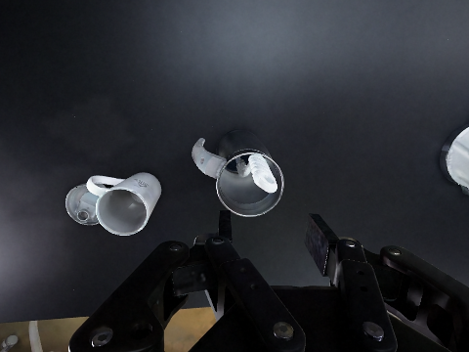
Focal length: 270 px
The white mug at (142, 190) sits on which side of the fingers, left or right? left
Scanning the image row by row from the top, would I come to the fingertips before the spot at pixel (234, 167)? no
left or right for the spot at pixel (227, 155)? left
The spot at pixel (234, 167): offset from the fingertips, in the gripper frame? 0.4 inches to the left, 1.4 inches down and 11.9 inches forward
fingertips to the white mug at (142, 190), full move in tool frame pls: 6.7 inches to the left, 2.7 inches down and 11.0 inches forward
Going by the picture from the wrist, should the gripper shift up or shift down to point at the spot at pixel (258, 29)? up
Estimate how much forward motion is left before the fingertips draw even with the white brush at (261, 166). 3.1 inches
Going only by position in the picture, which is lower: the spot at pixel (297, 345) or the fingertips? the spot at pixel (297, 345)
